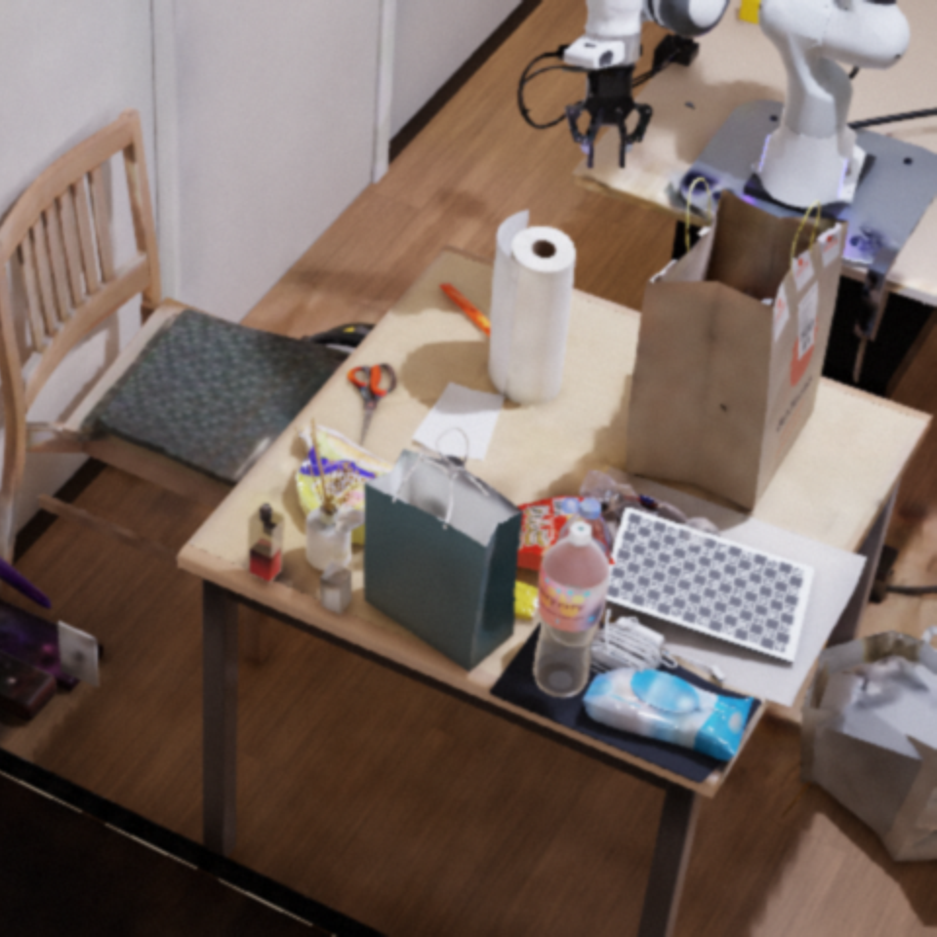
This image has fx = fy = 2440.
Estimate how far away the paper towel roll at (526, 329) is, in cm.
415.3
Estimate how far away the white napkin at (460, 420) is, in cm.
405.4
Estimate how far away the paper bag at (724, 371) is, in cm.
383.2
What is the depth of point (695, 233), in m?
4.49
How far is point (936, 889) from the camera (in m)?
4.25
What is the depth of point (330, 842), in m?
4.34
